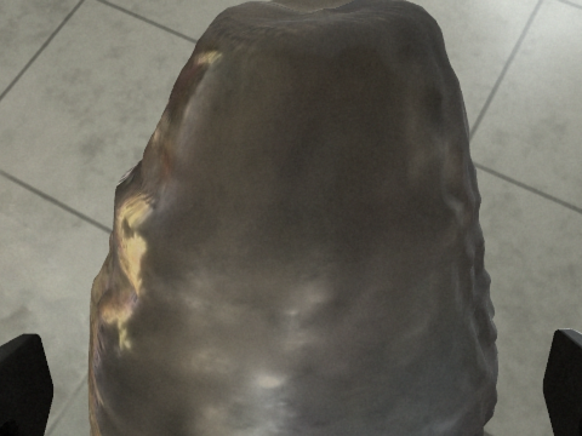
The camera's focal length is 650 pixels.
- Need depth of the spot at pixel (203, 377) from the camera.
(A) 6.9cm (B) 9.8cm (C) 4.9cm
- (B)
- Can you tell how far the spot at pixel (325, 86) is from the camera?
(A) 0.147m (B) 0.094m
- (B)
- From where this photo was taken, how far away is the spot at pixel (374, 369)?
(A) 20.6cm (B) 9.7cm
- (B)
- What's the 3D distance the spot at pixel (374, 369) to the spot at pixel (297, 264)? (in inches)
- 0.8in
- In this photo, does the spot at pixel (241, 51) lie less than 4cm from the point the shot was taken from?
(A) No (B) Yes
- (A)
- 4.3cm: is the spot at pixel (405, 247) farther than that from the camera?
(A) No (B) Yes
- (B)
